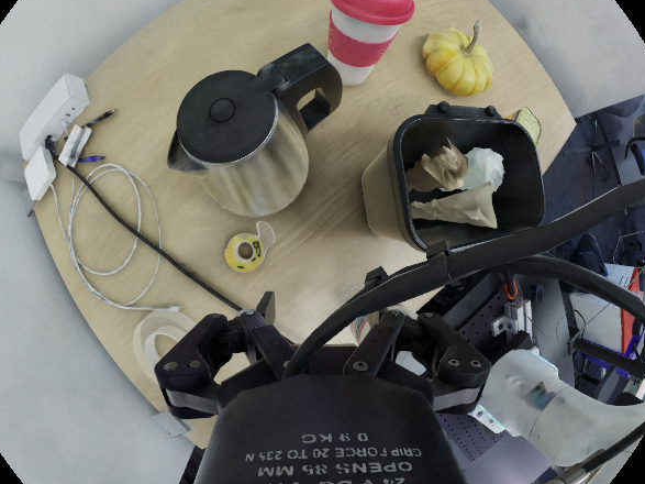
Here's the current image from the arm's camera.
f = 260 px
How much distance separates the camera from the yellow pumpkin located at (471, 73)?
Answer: 318 millimetres
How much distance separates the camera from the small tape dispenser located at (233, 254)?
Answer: 336 millimetres
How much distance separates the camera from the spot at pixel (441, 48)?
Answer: 316 millimetres
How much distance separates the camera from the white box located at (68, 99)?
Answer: 257 millimetres
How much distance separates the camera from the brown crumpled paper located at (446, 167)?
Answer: 243 millimetres
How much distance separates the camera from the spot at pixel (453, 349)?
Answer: 101 millimetres
